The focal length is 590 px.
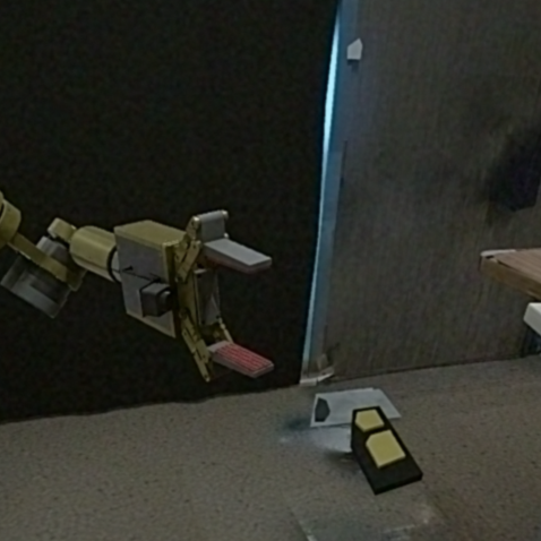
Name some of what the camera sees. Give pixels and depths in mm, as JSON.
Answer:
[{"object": "foot switch", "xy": [376, 447], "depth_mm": 1807}]

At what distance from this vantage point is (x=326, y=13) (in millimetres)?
1897

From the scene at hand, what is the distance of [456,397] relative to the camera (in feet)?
7.360

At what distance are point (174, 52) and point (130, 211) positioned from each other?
1.484ft

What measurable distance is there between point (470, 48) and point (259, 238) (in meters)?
0.944

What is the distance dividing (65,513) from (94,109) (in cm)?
112.1

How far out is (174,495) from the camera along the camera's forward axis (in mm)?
1587

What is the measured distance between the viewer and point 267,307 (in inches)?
82.34

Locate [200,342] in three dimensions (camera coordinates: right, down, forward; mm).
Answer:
(-64, 69, 536)

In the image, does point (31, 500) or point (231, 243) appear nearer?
point (231, 243)

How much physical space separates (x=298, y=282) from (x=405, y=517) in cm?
89.7

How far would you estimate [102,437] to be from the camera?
1.848m

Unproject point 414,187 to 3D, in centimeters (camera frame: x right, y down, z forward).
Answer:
(51.9, -27.8, 223.0)

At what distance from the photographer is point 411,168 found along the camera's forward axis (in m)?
2.202

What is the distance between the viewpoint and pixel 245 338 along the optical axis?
6.886ft

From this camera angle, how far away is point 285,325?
2141mm
